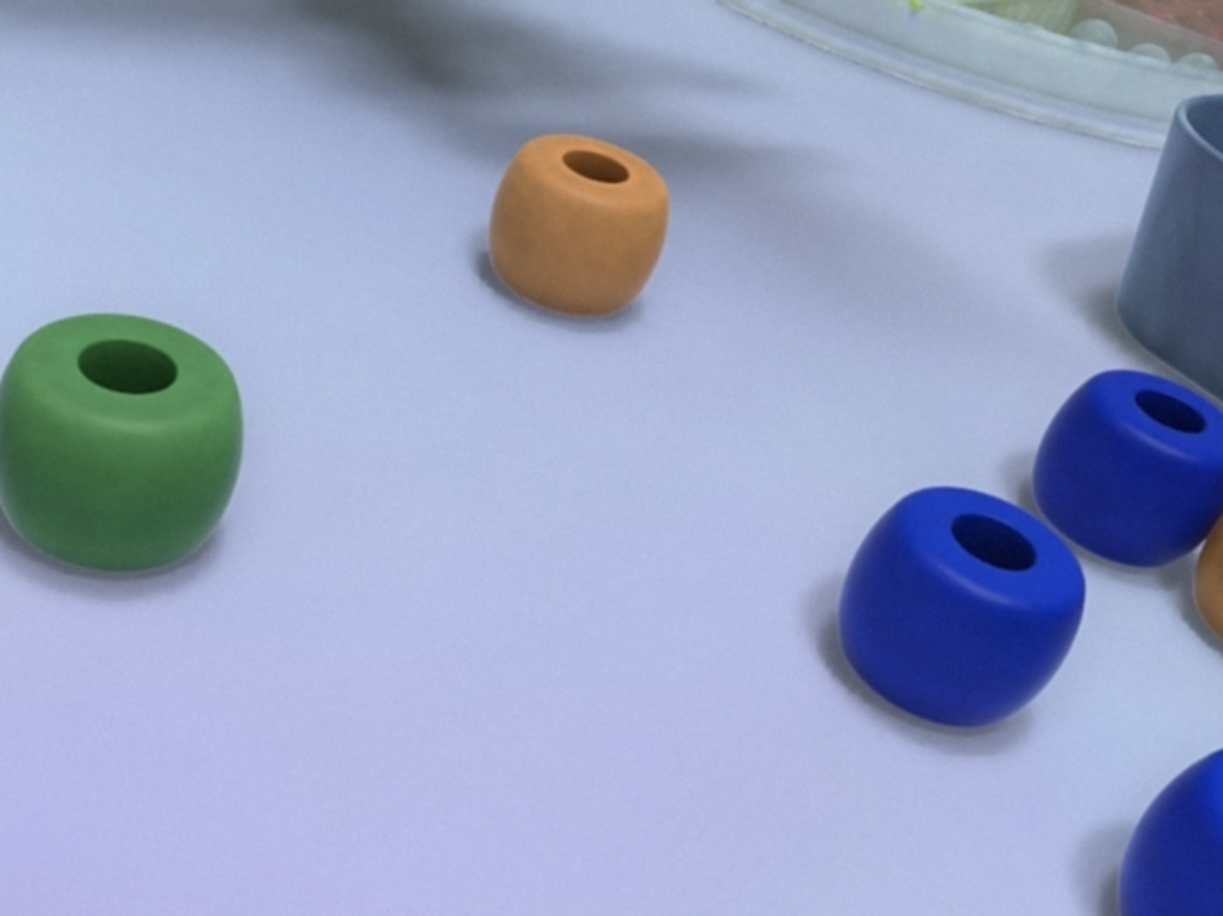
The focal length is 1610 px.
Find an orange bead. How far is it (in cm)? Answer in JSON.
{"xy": [584, 214], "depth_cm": 24.6}
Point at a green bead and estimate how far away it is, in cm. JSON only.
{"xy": [84, 393], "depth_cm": 17.4}
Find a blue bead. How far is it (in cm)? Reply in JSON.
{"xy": [937, 573], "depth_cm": 19.0}
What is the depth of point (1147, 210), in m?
0.300
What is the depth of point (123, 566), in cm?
18.2
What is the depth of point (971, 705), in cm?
19.5
